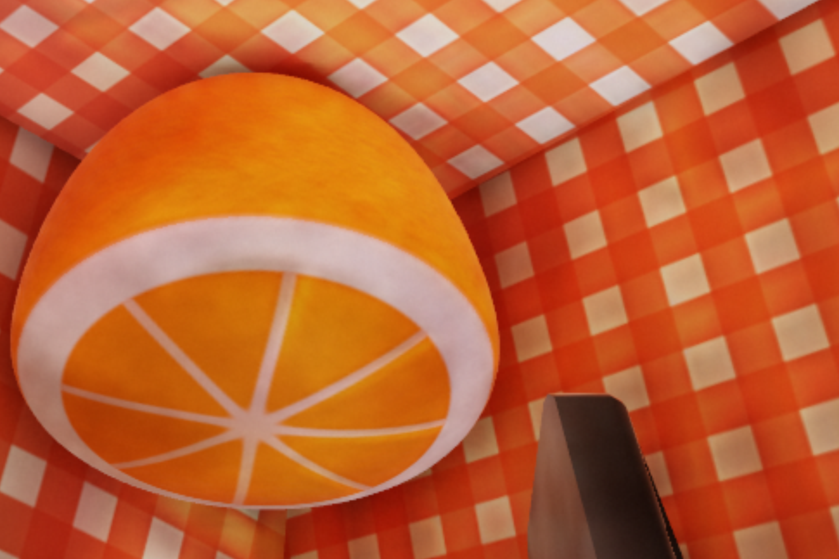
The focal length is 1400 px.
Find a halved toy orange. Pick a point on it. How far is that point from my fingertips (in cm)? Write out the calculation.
Where the fingertips would meet: at (226, 444), depth ~ 13.5 cm
Halved toy orange: at (224, 329), depth ~ 14.0 cm
Forward = object depth - fingertip depth = 14.0 - 13.5 = 0.5 cm
Right of the fingertips ~ 0.0 cm
Down from the fingertips ~ -1.1 cm
Distance = sqrt(forward**2 + right**2 + down**2) = sqrt(0.5**2 + 0.0**2 + (-1.1)**2) = 1.2 cm
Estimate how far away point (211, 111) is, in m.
0.147
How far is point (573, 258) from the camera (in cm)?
16.8
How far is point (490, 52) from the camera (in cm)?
16.3
